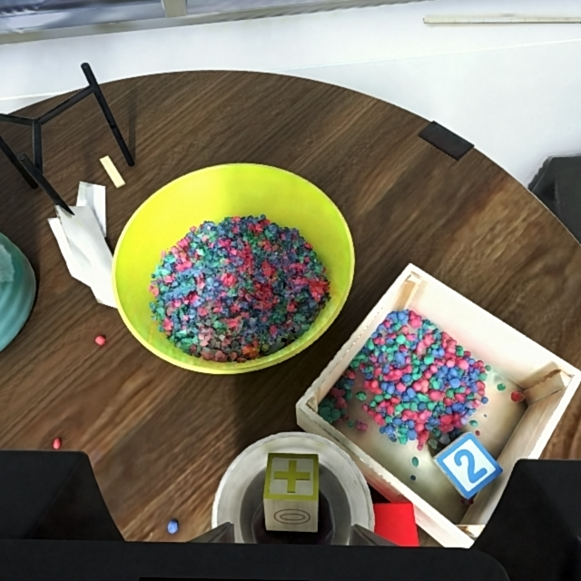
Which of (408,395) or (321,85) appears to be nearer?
(408,395)

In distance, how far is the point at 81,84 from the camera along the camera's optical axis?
80.5 centimetres

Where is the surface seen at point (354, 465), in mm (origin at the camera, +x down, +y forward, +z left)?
(89, 232, -32)

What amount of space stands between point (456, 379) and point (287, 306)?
137 mm

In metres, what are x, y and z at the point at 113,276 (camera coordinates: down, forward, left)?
(-0.010, 0.326, 0.126)

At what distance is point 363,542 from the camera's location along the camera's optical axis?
120 mm

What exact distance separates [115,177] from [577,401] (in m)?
0.448

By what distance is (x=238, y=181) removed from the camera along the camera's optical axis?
0.378 metres

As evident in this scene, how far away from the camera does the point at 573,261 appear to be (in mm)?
398

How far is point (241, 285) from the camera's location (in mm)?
365

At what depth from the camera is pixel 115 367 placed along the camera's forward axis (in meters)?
0.367

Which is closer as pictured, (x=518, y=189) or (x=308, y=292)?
(x=308, y=292)

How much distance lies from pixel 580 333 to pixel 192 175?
0.337 m

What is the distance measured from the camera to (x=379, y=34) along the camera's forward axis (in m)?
0.837

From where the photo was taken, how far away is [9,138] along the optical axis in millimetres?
483

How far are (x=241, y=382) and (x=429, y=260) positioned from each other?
19.4 centimetres

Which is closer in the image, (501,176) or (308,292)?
(308,292)
